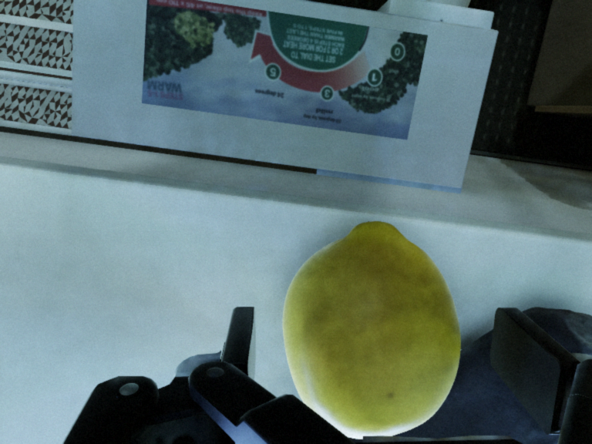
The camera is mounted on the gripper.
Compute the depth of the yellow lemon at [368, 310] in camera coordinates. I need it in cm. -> 14.5 centimetres.
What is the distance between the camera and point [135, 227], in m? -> About 0.197 metres from the camera.
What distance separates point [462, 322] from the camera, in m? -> That's 0.212 metres.
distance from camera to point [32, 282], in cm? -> About 20.3 centimetres from the camera.
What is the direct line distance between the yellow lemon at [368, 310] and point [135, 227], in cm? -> That's roughly 10.7 centimetres.
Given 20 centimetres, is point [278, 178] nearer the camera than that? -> no
